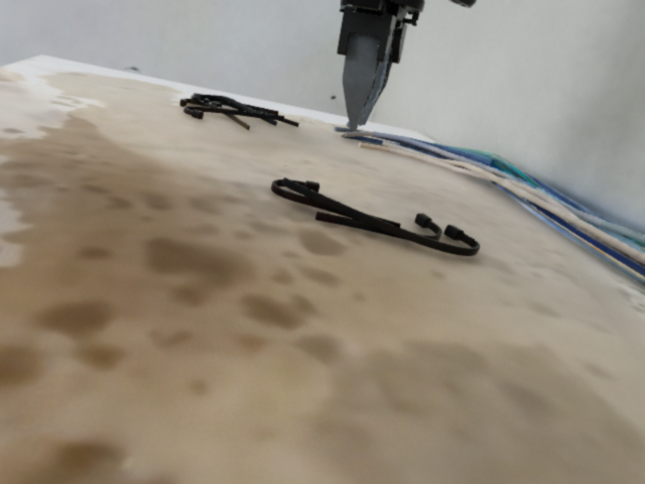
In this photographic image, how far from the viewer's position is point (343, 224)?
30.8 cm

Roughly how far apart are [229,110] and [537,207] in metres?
0.348

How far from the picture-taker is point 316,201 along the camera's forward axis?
316mm

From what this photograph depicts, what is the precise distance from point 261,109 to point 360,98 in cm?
30.6

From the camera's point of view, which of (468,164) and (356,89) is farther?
(468,164)

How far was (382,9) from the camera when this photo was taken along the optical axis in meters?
0.351

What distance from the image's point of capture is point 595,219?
0.439m

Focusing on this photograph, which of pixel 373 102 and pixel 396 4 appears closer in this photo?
pixel 396 4

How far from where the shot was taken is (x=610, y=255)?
0.373 metres

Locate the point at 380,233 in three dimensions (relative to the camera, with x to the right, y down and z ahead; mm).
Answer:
(37, -5, 309)

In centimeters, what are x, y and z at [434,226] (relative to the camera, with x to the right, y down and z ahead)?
(7.7, -1.1, 33.6)

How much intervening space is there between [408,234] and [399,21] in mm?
201

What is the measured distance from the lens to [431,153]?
0.632 meters

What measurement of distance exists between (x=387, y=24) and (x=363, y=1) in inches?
1.23

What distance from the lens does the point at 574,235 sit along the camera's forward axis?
1.330ft

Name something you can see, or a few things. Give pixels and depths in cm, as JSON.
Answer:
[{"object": "cream-white cable", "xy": [456, 168], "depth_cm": 57.7}, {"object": "black zip tie", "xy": [337, 218], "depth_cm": 30.7}]

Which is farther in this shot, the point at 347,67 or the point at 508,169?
the point at 508,169

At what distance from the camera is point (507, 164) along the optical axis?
0.587 m
